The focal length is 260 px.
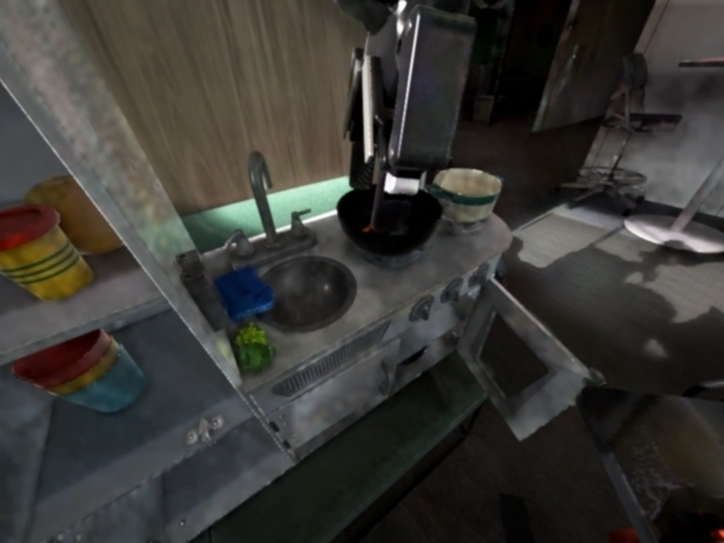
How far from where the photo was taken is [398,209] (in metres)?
0.165

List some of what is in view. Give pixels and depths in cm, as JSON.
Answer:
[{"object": "sink basin", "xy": [298, 310], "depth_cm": 46.5}, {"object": "cream pot", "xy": [479, 188], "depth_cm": 55.3}, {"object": "small yellow cup", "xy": [49, 254], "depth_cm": 17.7}, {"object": "green toy", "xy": [258, 353], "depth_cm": 29.8}]

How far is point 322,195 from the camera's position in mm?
882

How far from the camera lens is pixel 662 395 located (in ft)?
1.233

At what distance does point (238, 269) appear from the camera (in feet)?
1.446

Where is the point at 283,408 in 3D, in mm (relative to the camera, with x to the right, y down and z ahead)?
(-112, 199, 376)

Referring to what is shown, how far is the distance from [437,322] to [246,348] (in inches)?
18.84

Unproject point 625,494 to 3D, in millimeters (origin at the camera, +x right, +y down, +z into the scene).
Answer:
(301, 256, 301)

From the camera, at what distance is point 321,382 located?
0.399m

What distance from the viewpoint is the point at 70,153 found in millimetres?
129

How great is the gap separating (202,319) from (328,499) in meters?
0.521

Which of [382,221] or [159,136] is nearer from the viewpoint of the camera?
[382,221]

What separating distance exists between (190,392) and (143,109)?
2.246 ft

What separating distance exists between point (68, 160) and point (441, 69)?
184mm

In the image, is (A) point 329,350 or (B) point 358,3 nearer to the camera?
(B) point 358,3

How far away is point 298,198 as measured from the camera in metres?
0.856

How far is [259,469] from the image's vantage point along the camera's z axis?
547mm

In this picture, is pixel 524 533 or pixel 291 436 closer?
pixel 291 436
